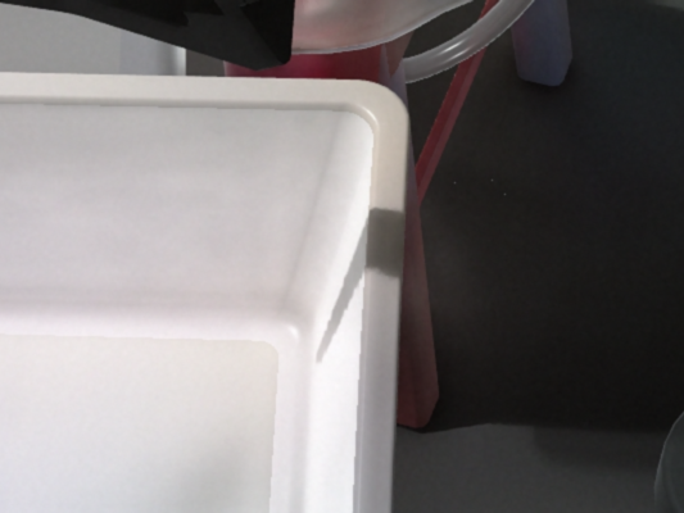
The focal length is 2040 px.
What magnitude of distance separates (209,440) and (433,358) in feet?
1.99

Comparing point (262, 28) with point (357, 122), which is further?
point (357, 122)

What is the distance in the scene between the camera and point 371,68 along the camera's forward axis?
897mm

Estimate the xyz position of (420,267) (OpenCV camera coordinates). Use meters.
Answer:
(0.040, 0.006, 1.042)

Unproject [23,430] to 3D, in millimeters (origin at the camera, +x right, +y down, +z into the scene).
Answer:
(-80, 44, 512)

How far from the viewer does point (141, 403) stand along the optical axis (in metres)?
0.52

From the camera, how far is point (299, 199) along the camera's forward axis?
0.50 meters

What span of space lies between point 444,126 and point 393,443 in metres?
0.64

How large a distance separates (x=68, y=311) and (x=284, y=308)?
56 mm

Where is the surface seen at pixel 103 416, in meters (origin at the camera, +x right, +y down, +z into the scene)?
(-0.060, 0.040, 0.514)

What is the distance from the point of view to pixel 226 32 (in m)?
0.39

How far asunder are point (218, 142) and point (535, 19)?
0.73 meters

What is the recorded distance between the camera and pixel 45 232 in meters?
0.51

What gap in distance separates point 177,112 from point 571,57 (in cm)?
80.3

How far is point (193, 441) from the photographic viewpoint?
1.673 feet

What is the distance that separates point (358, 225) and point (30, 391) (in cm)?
10.2

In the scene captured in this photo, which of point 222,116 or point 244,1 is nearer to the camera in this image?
point 244,1

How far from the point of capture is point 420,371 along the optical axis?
109.2 centimetres

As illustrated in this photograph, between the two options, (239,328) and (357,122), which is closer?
(357,122)

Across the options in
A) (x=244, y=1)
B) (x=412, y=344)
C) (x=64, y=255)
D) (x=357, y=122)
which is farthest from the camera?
(x=412, y=344)

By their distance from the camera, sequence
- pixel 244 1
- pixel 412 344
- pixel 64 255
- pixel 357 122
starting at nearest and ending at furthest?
pixel 244 1, pixel 357 122, pixel 64 255, pixel 412 344

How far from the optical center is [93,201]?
1.655 feet

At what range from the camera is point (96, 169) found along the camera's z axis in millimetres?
497
